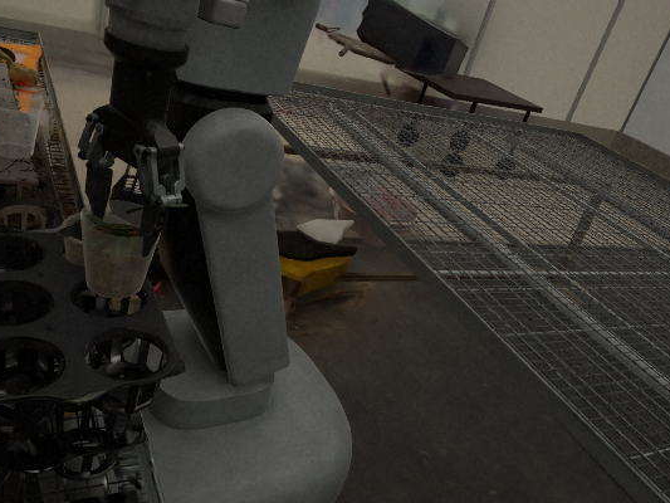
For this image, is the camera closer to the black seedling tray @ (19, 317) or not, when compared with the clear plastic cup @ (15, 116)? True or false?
True

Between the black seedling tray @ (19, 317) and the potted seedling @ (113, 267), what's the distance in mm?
~137mm

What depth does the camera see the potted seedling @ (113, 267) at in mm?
The camera is 593mm from the potted seedling @ (113, 267).

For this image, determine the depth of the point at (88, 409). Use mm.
Its depth is about 605mm.

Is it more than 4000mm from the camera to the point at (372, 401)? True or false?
False

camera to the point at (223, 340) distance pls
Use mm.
The depth is 1032mm.

